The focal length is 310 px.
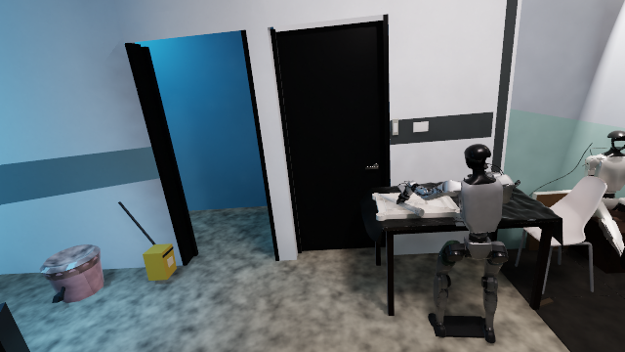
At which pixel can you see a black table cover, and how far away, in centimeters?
(423, 224), 196.9 centimeters

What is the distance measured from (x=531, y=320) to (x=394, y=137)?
1620mm

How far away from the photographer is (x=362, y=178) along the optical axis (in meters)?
2.874

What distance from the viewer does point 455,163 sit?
2.638m

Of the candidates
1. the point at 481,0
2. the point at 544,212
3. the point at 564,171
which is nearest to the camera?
the point at 544,212

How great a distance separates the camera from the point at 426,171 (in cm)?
267.4

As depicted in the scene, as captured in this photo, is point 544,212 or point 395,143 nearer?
point 544,212

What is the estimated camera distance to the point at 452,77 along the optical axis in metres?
2.418

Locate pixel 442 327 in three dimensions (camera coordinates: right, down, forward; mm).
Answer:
(861, 997, 2019)

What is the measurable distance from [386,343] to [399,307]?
35.7cm

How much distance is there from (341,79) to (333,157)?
0.691 m

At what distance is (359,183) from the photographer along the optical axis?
2892 millimetres

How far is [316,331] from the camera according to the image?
2163mm

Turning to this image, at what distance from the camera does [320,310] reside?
7.730ft

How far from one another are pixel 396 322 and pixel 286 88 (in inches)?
80.12

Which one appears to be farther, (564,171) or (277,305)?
(564,171)

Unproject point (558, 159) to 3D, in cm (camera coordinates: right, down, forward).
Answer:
(207.3, -13.6, 257.9)

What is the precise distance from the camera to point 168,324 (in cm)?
236.8
